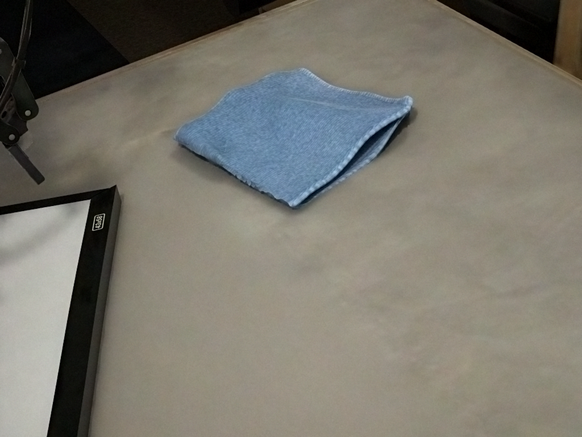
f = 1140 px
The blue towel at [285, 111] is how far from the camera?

0.929 m.

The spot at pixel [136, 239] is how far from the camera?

0.843 m.

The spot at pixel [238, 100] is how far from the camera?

0.950 m.

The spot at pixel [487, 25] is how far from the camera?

2.209 m.

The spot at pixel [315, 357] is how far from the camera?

0.702 m.

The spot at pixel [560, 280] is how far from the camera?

0.720 m.

